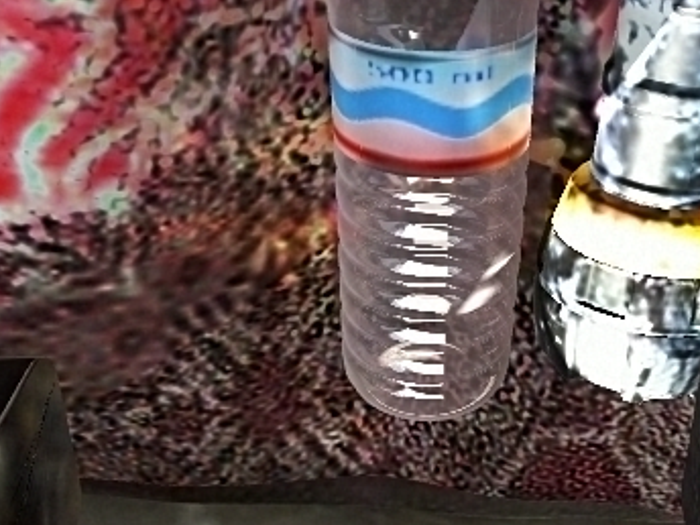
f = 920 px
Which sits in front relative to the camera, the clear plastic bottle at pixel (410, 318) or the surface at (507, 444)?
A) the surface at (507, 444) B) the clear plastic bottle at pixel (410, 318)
B) the clear plastic bottle at pixel (410, 318)

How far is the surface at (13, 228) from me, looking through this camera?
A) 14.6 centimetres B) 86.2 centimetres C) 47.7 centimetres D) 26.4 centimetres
D) 26.4 centimetres

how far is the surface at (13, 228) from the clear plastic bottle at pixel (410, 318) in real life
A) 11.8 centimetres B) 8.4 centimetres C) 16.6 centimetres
A) 11.8 centimetres

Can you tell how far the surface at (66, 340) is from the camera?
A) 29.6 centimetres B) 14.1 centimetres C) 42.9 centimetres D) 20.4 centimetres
A) 29.6 centimetres

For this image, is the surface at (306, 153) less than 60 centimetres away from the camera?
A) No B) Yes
B) Yes

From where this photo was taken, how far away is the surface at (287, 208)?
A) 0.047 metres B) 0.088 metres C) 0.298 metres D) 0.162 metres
C) 0.298 metres

